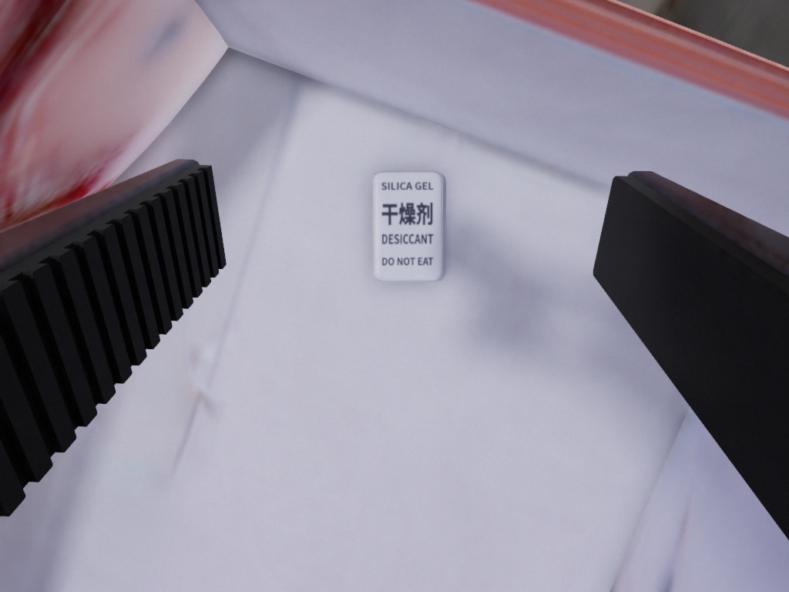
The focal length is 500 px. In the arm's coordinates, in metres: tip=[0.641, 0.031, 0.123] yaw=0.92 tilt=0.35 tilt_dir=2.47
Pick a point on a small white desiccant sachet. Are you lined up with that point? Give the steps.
Small white desiccant sachet: pixel (413, 195)
Spot straight below the gripper: (409, 217)
Gap right in the image ≈ 0.002 m
Gap up in the image ≈ 0.009 m
Image right, in the arm's axes = (cos(yaw), sin(yaw)) = (cos(0.92), sin(0.92)) = (0.606, 0.796)
Image up, in the arm's axes = (-sin(yaw), cos(yaw)) = (-0.796, 0.606)
Move = gap right * image right + gap up * image up = 0.002 * (0.606, 0.796) + 0.009 * (-0.796, 0.606) = (-0.006, 0.007) m
New position = tip + move = (0.641, 0.031) + (-0.006, 0.007) = (0.635, 0.038) m
Distance to move = sqrt((-0.006)^2 + 0.007^2) = 0.009 m
Lined up (within 0.02 m)? 0.009 < 0.02, so yes
